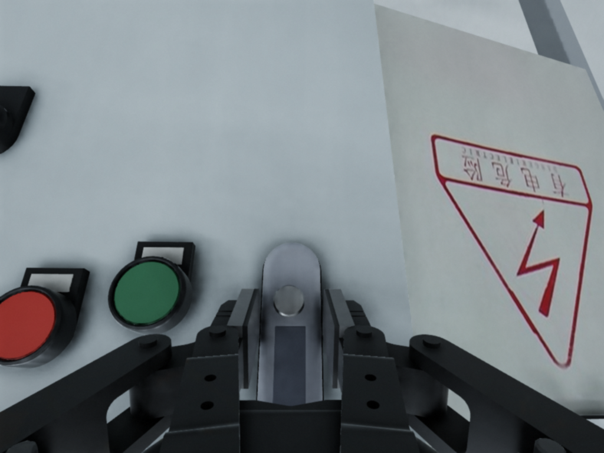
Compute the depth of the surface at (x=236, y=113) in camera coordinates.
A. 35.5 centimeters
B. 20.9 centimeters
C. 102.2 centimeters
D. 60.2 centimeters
B

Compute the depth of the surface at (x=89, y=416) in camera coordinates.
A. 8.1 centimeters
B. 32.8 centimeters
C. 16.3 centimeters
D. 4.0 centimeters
A

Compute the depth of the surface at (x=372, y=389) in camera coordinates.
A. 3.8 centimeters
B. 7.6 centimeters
B

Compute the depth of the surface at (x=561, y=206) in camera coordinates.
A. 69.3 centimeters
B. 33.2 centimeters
B

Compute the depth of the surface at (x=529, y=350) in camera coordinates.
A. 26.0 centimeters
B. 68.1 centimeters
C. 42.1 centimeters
A

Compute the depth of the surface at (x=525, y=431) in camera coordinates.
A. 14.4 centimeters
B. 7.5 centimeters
B

